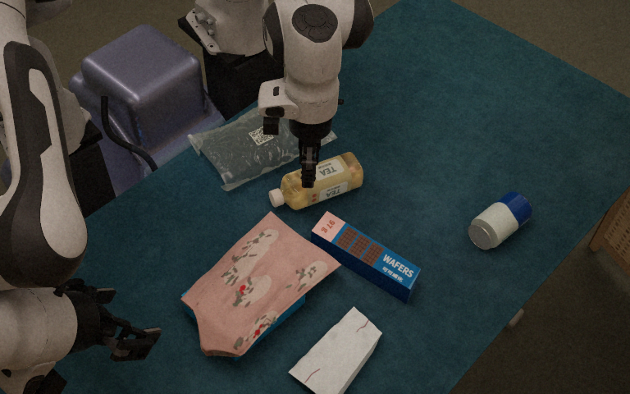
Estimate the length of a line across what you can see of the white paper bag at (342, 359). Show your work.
True span: about 8.3 cm
Edge pixels: (321, 339), (357, 373)
Span in pixels = sqrt((357 - 321)^2 + (373 - 339)^2) = 50 px
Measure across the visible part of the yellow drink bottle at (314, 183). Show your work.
True span: about 16.4 cm
Edge pixels: (283, 195), (361, 166)
Span in pixels = sqrt((361 - 283)^2 + (195 - 166)^2) = 83 px
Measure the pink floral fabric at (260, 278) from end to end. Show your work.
True span: about 25.7 cm
Edge pixels: (199, 335), (304, 238)
Span in pixels = sqrt((304 - 199)^2 + (335 - 238)^2) = 143 px
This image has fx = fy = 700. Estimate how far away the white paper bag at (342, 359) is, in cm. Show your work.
Depth = focal length * true span / span in pixels = 700 * 8.3 / 50 = 116.2 cm
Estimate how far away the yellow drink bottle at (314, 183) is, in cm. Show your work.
Depth = focal length * true span / span in pixels = 700 * 16.4 / 83 = 138.3 cm
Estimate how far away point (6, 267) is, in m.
0.665
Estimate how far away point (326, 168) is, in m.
1.356
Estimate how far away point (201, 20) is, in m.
1.619
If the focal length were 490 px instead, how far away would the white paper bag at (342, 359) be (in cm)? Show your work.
Depth = focal length * true span / span in pixels = 490 * 8.3 / 50 = 81.3 cm
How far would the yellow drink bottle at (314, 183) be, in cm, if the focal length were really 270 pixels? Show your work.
Depth = focal length * true span / span in pixels = 270 * 16.4 / 83 = 53.3 cm
